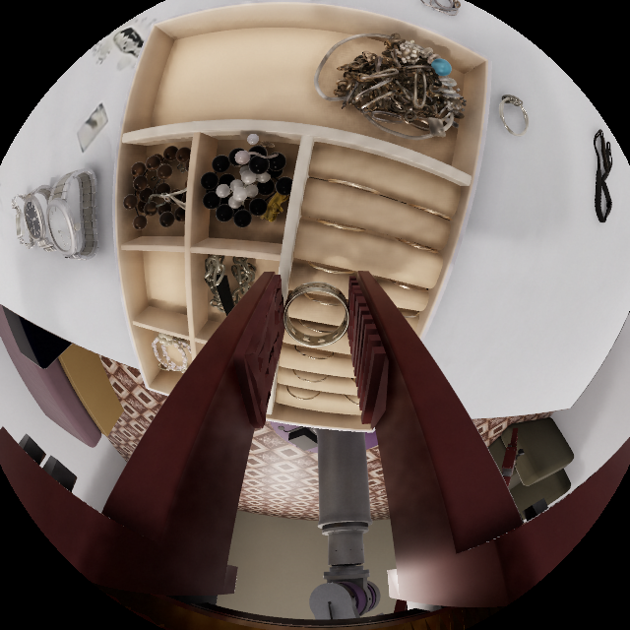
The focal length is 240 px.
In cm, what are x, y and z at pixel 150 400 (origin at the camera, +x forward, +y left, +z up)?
(135.2, 117.0, -60.4)

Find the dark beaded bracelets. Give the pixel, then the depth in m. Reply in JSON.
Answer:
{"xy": [163, 187], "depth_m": 0.083}

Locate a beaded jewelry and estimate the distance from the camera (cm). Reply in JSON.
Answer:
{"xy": [245, 189], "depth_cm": 7.9}

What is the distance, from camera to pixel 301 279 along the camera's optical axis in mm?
96

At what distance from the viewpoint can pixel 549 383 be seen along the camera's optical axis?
158 millimetres

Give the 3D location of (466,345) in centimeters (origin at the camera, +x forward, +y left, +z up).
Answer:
(13.4, -9.8, -1.9)

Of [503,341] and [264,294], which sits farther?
[503,341]

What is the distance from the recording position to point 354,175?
0.253 feet

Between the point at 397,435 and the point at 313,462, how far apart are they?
192.7cm

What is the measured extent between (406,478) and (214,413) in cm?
2.9

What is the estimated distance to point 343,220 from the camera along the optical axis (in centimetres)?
8.6

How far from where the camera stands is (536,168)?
0.250 feet

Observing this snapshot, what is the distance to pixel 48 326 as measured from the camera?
0.14m

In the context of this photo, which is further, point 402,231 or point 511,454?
point 511,454

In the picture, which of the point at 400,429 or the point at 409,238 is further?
the point at 409,238

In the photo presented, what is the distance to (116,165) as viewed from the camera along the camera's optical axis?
6.5 cm

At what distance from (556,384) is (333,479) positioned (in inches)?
24.99

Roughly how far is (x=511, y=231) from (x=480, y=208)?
27mm

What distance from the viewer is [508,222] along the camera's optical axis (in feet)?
0.31

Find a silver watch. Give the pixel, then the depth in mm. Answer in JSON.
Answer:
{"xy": [65, 229], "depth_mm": 74}
